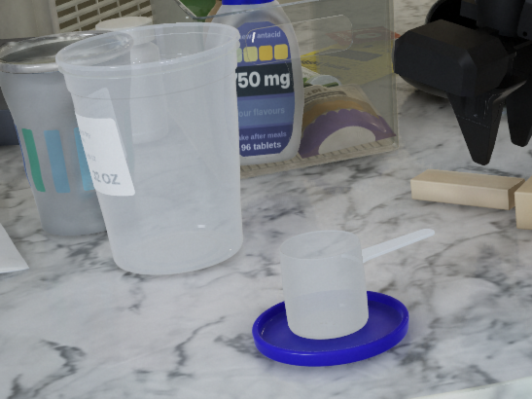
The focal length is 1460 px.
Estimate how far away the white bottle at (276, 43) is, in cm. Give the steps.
Physical size ≈ 3.9 cm
Opposite edges: (247, 48), (297, 40)
Apparent size = √((297 - 247)² + (48 - 40)²) = 51 px
Distance from the camera = focal length · physical size / apparent size = 1460 · 3.9 / 51 = 111.6 cm
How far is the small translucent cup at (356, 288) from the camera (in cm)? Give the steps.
Physical size ≈ 5.2 cm
Opposite edges: (356, 235), (357, 330)
Apparent size = √((357 - 356)² + (330 - 235)²) = 95 px
Distance from the camera = focal length · physical size / apparent size = 1460 · 5.2 / 95 = 79.9 cm
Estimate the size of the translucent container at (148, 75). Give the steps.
Physical size ≈ 16.9 cm
Opposite edges: (147, 25), (151, 275)
Apparent size = √((151 - 147)² + (275 - 25)²) = 250 px
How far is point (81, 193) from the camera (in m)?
0.99
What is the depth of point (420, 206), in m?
0.98
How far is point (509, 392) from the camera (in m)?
0.72
